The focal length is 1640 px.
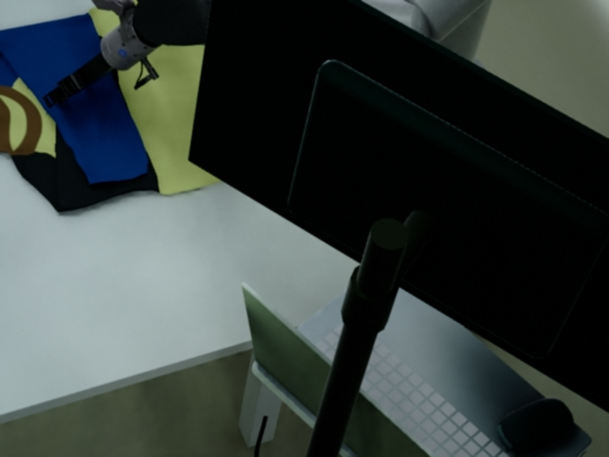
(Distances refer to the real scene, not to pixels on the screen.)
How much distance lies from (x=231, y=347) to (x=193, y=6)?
1.493ft

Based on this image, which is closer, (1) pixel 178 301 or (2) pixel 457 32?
(1) pixel 178 301

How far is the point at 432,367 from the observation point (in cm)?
206.0

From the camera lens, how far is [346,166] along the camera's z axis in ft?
5.369

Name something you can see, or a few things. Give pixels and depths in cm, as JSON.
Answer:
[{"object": "black mouse", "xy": [543, 424], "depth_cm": 200.2}]

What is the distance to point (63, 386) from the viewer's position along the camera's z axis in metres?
2.130

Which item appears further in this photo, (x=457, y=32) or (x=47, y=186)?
(x=457, y=32)

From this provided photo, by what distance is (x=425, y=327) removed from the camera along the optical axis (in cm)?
209.5

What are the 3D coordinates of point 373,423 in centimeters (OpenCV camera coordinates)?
(7.6, 21.4, 179.9)

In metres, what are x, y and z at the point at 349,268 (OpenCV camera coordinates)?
(0.063, 0.056, 2.286)

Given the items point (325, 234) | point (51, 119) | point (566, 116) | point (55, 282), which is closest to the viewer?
point (566, 116)

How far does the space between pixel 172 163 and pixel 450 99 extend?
876 mm

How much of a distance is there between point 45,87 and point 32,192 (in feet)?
0.595

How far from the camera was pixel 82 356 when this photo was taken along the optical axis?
7.080ft

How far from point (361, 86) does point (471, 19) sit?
3.388 feet

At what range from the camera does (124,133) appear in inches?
92.87

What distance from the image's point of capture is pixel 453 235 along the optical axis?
1616mm

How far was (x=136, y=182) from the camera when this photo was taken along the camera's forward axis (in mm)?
2314
